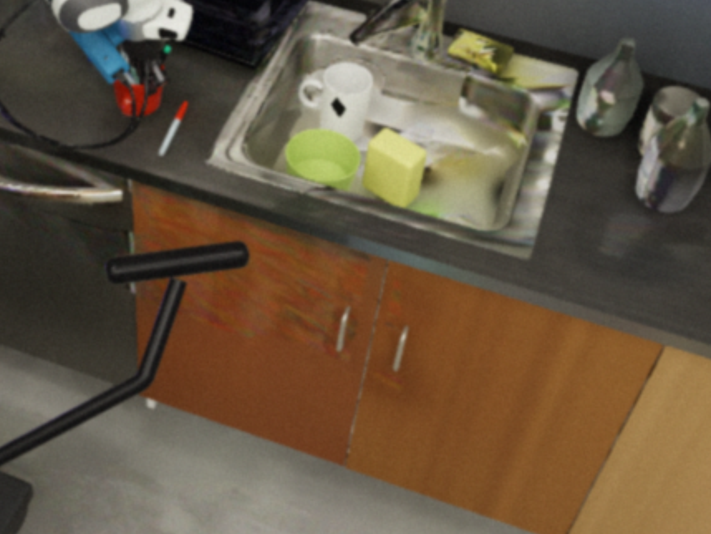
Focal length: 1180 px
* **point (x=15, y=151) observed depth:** 213 cm.
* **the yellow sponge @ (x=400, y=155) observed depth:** 217 cm.
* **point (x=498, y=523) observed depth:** 266 cm.
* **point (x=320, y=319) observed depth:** 222 cm.
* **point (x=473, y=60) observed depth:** 228 cm.
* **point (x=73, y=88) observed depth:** 213 cm.
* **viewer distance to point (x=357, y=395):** 236 cm.
